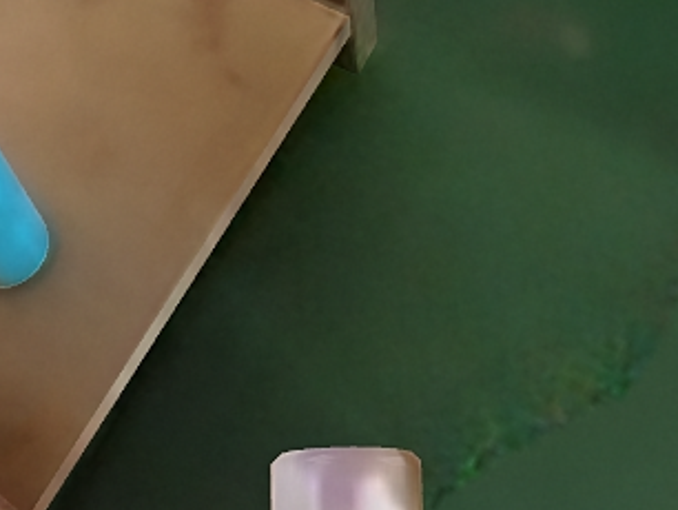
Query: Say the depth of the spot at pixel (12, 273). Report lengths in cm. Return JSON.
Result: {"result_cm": 88.7}
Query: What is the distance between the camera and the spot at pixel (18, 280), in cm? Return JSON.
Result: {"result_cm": 90.0}
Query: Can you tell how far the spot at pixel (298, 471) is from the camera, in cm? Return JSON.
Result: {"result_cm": 14.0}
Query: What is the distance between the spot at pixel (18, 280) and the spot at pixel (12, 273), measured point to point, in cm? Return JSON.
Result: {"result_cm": 1.4}
